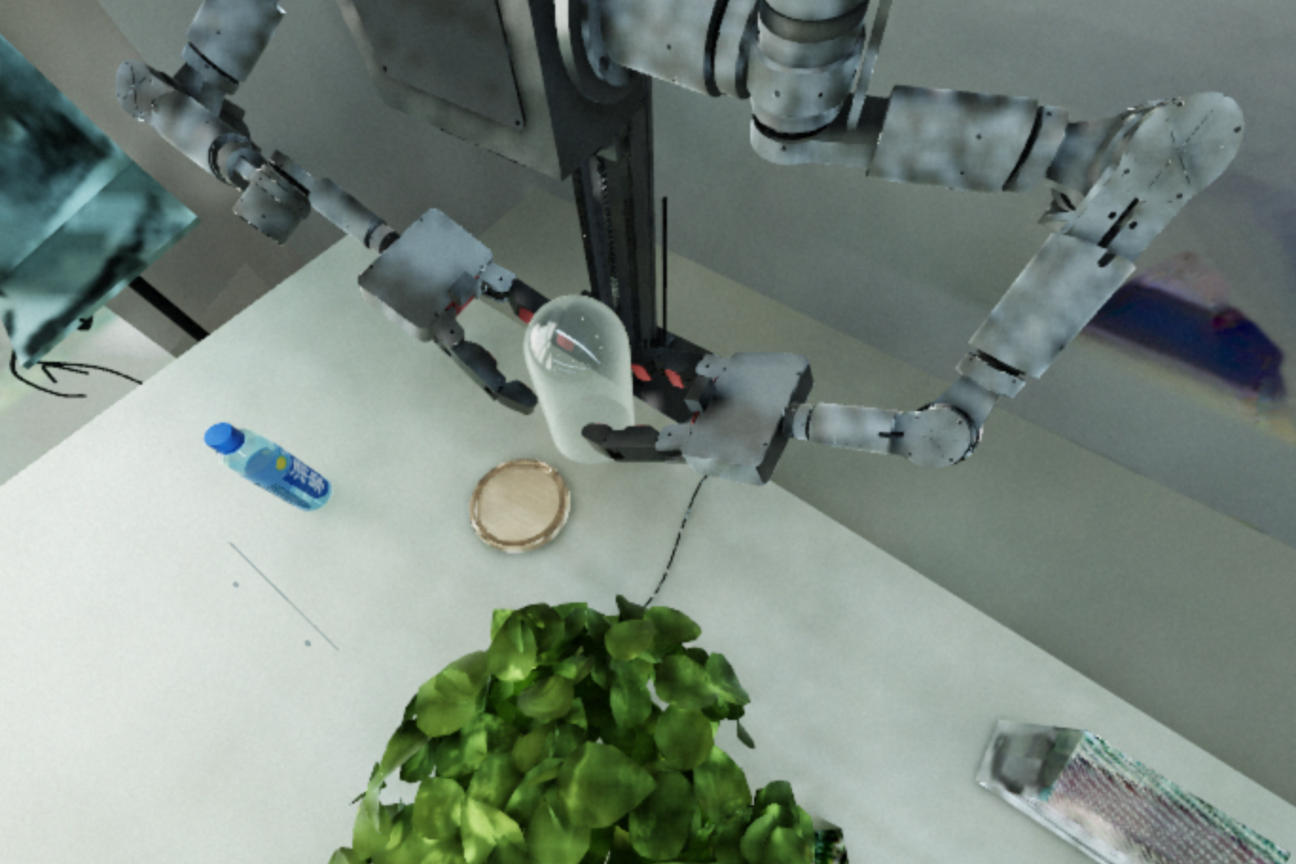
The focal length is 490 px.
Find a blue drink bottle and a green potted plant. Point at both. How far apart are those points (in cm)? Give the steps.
Blue drink bottle: pixel (262, 467), depth ≈ 71.7 cm
Green potted plant: pixel (654, 851), depth ≈ 40.0 cm
Difference in the image plane ≈ 66.6 cm
Depth difference = 71.7 - 40.0 = 31.7 cm
Total distance = √(difference in the image plane² + depth difference²) = √(66.6² + 31.7²) = 73.8 cm
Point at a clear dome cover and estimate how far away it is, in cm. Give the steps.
Position in the image: (576, 383)
Opposite edges: (538, 394), (630, 363)
Size in pixels = √((630 - 538)² + (394 - 363)²) = 97 px
True size ≈ 14.0 cm
Distance = focal length · true size / size in pixels = 490 · 14.0 / 97 = 70.7 cm
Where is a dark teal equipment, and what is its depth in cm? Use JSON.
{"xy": [23, 222], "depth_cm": 90.4}
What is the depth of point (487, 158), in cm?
200.7
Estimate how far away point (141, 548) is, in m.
0.832
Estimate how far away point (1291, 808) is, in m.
0.642
